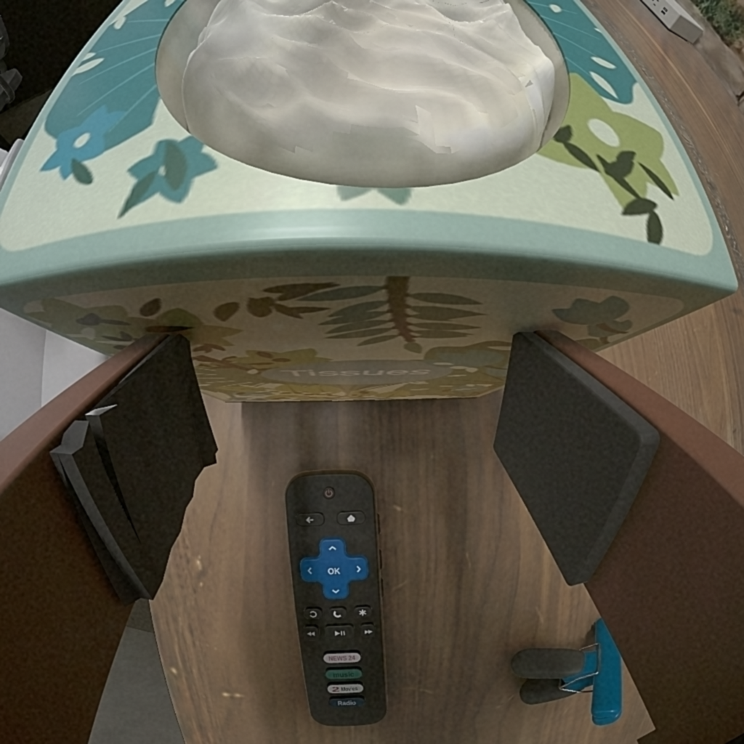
What's the horizontal offset of the black tv remote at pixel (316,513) from the tool tip in this view (cm)? Format: JSON Count right as positive. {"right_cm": -1.6}
Measured only along the gripper's pointing direction, how far away from the fingertips is the black tv remote (cm)? Format: JSON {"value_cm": 5.7}
